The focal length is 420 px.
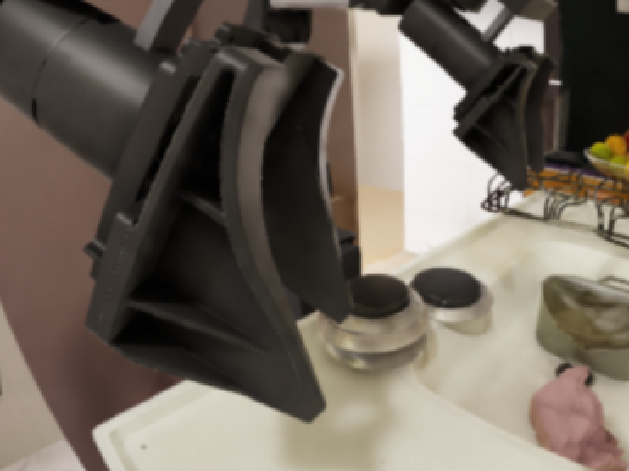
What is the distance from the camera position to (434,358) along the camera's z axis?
46.8 centimetres

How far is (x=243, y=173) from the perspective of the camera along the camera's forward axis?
98 mm

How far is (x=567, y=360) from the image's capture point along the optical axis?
1.620ft

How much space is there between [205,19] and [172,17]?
1154mm

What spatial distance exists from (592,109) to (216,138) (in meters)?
1.45

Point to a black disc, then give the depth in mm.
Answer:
(392, 293), 418 mm

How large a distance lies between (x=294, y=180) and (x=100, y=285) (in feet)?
0.33

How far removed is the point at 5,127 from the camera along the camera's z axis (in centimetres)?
73.6

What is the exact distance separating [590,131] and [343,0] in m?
1.15

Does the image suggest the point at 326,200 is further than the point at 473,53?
No

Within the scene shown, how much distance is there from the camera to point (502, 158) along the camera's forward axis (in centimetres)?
35.7

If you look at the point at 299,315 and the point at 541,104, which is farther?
the point at 299,315

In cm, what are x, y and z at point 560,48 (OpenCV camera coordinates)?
(82.0, -65.8, 115.7)

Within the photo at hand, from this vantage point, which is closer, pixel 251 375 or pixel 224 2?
pixel 251 375

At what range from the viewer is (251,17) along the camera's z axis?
1.883 ft

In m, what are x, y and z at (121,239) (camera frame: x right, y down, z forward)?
(-0.051, 0.000, 0.103)

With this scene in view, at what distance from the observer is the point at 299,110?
6.98 inches

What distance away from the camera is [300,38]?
1.959 ft
